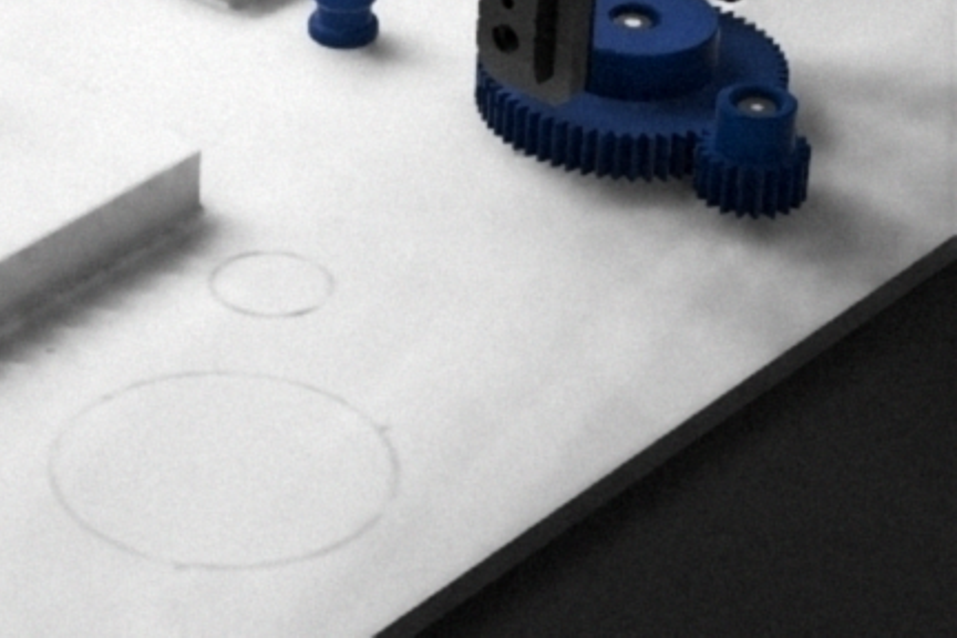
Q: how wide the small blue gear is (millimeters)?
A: 22 millimeters
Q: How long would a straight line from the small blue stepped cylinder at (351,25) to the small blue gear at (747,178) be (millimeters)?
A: 99 millimeters
